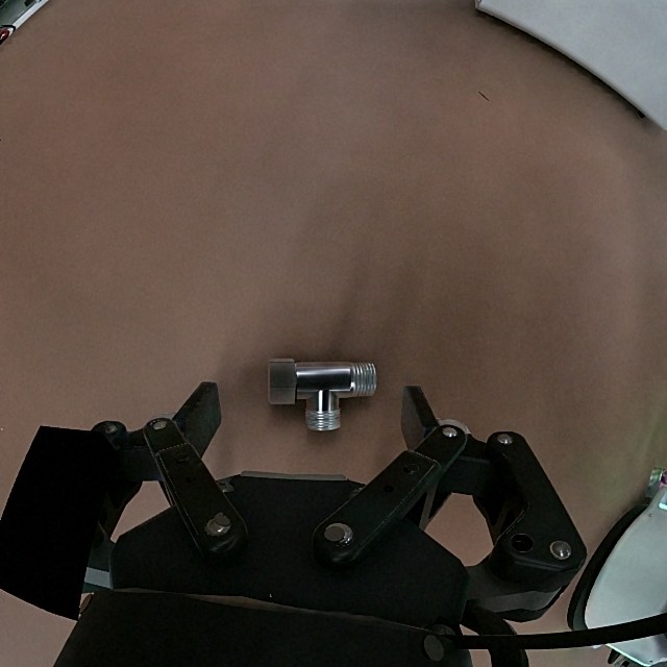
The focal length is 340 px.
[request] How far away does the silver metal fitting seen at (321, 389) sit from the point where this was shot? Measure in cm. Round it.
[reply] Its depth is about 18 centimetres.
[request] For the point at (571, 252) and the point at (14, 299), whose distance to the camera is larger?
[reply] The point at (571, 252) lies farther out.
[request] Distance from camera to the point at (595, 81) minus distance to the point at (509, 0): what is it? Measure in cm. Round it.
[reply] 7 centimetres, approximately.
